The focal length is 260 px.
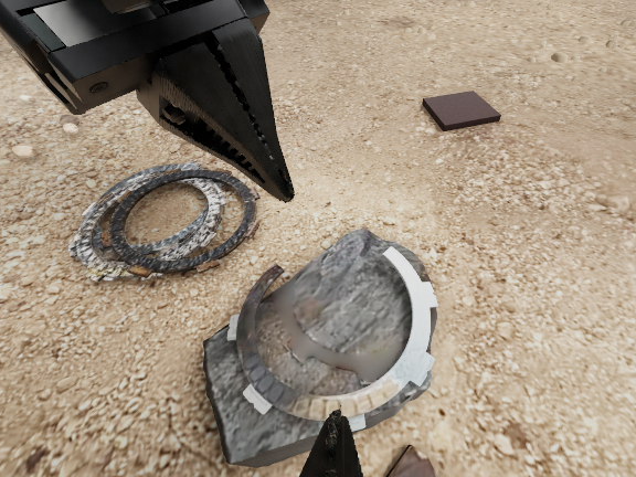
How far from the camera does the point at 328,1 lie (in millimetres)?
685

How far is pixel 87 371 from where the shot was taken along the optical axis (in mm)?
188

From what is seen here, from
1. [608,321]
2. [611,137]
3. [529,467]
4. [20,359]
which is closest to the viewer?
[529,467]

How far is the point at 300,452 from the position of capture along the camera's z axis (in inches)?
5.43

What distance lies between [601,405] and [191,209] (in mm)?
330

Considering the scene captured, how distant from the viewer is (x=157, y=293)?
0.723 feet

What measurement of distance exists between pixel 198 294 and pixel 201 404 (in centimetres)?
7.6

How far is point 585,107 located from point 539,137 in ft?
0.36

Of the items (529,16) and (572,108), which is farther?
(529,16)

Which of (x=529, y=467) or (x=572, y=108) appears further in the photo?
(x=572, y=108)

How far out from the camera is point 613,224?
0.608 ft

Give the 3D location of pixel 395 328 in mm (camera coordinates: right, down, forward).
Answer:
(46, 50, 143)

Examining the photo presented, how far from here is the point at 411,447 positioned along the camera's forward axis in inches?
5.05

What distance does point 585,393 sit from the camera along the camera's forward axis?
13.1cm

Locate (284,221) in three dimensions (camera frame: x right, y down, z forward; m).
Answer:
(-0.026, -0.015, 0.244)

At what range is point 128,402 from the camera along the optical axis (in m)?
0.17

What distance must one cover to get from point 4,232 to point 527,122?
0.54 metres

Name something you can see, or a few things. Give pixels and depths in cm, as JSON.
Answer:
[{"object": "brown tile", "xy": [472, 105], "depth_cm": 30.8}, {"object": "mottled grey clutch plate", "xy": [167, 243], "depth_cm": 24.1}, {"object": "broken clutch plate", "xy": [271, 388], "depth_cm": 13.2}]
